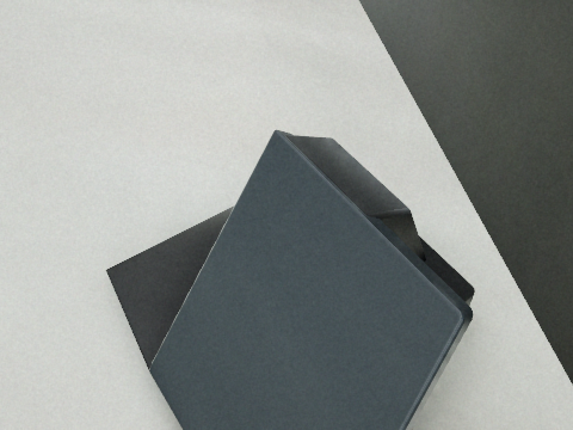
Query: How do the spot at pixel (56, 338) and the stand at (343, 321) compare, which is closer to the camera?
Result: The stand at (343, 321).
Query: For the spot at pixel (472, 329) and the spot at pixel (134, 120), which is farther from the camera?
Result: The spot at pixel (134, 120).
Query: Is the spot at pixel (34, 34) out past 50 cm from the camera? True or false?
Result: False.
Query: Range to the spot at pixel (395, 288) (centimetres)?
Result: 12.0 cm.
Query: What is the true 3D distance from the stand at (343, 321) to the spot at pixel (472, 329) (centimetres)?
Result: 6.6 cm.
